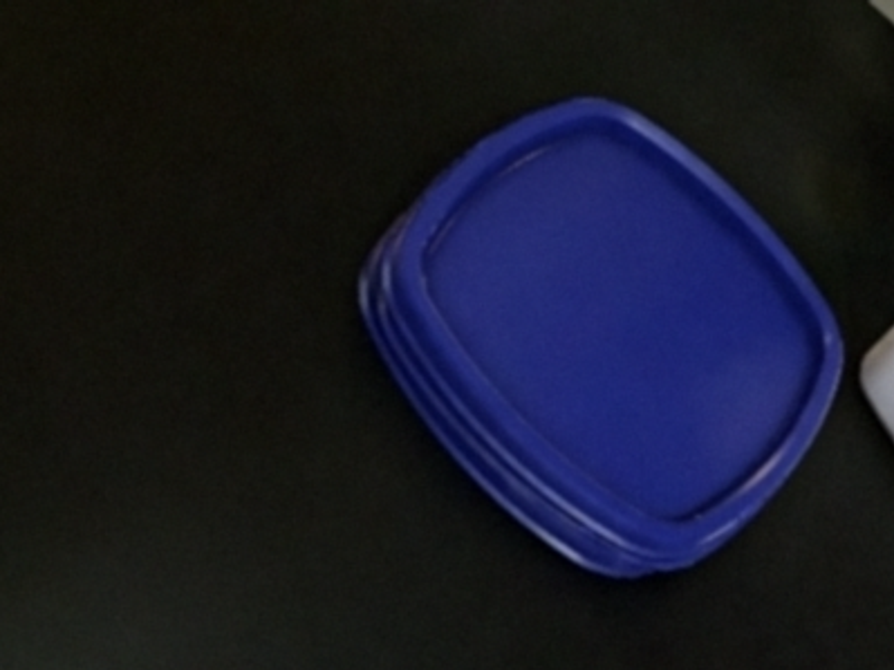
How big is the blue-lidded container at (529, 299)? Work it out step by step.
Real size ≈ 17.2 cm
Edges: (441, 172), (768, 499)
Size in pixels = √((768 − 441)² + (499 − 172)²) = 462 px
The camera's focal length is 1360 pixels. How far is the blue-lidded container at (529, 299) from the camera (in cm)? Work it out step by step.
Depth = focal length × real size / size in pixels = 1360 × 17.2 / 462 = 50.6 cm
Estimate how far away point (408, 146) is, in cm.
54.6
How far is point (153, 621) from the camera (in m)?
0.418
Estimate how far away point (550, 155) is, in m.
0.544
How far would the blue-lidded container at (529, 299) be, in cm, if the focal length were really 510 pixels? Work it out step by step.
Depth = focal length × real size / size in pixels = 510 × 17.2 / 462 = 19.0 cm
